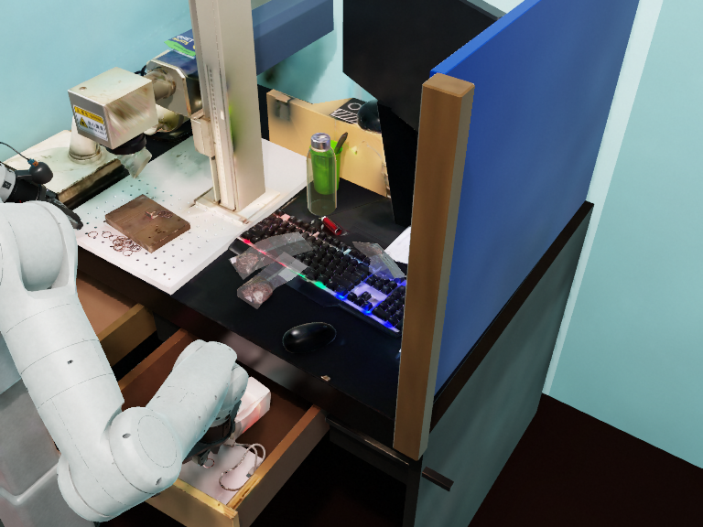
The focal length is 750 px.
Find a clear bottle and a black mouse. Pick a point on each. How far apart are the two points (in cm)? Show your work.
Clear bottle: at (319, 185), depth ≈ 160.9 cm
Black mouse: at (303, 337), depth ≈ 134.9 cm
Offset in the image plane ≈ 30.2 cm
Depth offset = 160.9 − 134.9 = 26.0 cm
Distance = √(offset in the image plane² + depth offset²) = √(30.2² + 26.0²) = 39.9 cm
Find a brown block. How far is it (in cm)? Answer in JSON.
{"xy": [163, 232], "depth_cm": 156.0}
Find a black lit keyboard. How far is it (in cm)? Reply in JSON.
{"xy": [343, 276], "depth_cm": 149.0}
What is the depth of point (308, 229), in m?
1.597
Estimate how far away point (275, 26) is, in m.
1.661
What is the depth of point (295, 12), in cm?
171.0
